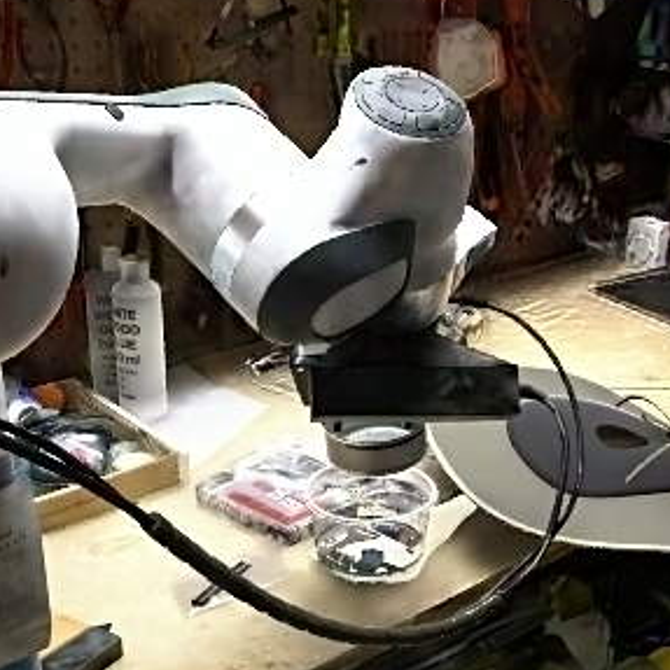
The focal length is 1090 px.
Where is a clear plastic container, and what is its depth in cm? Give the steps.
Location: (335, 507)
Endpoints: (312, 522), (426, 525)
Span in the image = √((426 − 312)² + (525 − 522)²) = 114 px
Physical span ≈ 9.7 cm
Depth = focal length × physical span / span in the image = 1090 × 9.7 / 114 = 92.7 cm
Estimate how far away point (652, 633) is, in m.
1.203
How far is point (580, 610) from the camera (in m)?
1.049
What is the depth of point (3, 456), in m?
0.671
